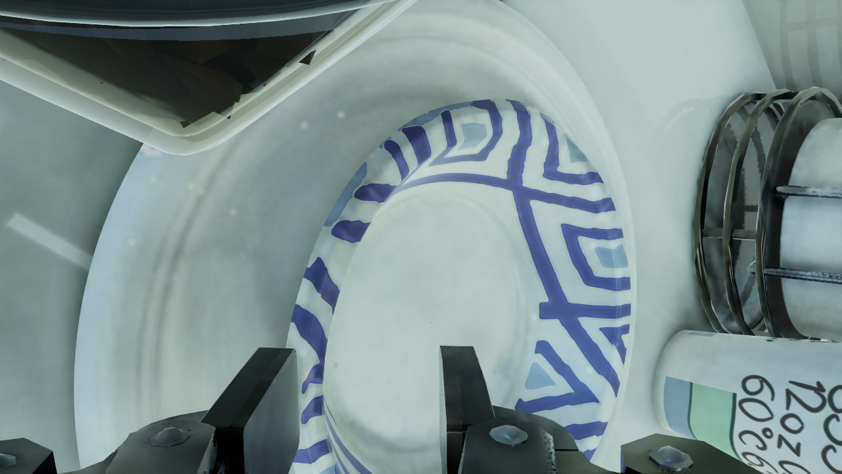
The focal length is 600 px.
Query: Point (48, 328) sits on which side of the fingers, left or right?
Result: left
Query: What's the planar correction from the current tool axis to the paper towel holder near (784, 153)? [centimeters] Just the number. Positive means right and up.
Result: (21.5, 4.6)
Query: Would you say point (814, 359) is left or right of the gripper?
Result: right
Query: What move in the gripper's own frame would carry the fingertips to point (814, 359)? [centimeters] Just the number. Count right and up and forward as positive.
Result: (19.6, -4.9, 15.0)
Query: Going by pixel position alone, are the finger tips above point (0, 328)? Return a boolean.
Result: false
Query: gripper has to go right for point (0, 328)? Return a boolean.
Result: false
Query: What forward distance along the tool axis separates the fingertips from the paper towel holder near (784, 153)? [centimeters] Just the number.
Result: 22.0
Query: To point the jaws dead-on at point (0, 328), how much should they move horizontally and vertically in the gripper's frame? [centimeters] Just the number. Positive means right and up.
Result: (-8.5, 1.0)
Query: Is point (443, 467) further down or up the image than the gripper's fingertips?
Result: down
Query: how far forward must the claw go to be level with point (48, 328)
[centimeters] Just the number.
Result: 1.8
